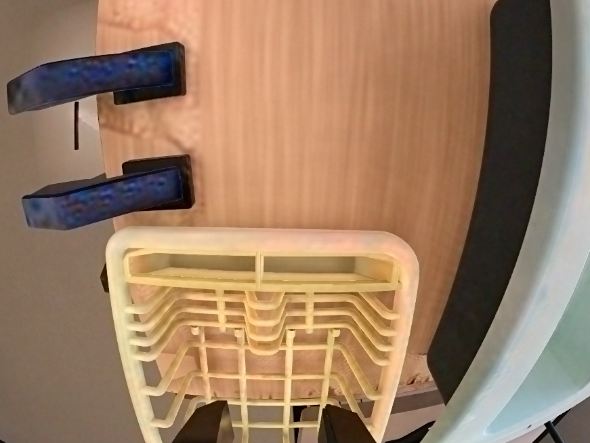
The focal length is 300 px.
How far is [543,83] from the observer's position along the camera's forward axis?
0.08 meters

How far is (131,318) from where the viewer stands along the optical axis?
4.46 inches

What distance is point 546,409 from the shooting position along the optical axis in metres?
0.12

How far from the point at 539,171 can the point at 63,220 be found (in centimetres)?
18.9

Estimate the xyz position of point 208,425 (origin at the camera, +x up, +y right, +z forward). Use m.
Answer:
(-0.067, -0.028, 0.081)

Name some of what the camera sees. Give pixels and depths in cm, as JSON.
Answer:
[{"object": "blue clamp", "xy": [72, 84], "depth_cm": 8.2}, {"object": "yellow dish rack", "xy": [383, 254], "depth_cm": 11.4}]

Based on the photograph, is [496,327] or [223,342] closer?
[496,327]

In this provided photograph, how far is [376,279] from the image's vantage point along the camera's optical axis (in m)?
0.13

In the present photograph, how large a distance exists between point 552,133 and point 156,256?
163mm

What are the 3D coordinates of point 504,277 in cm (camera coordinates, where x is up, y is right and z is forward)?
(-2.6, 9.6, 11.4)

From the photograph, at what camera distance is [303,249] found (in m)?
0.11

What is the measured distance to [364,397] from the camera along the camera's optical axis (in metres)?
0.23

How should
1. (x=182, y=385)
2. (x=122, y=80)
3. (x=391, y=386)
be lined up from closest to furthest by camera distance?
(x=122, y=80)
(x=391, y=386)
(x=182, y=385)

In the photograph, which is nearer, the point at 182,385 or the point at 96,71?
the point at 96,71

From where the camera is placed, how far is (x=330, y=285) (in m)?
0.12

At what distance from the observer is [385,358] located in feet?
0.41

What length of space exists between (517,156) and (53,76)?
189 millimetres

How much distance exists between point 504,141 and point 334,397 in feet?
0.74
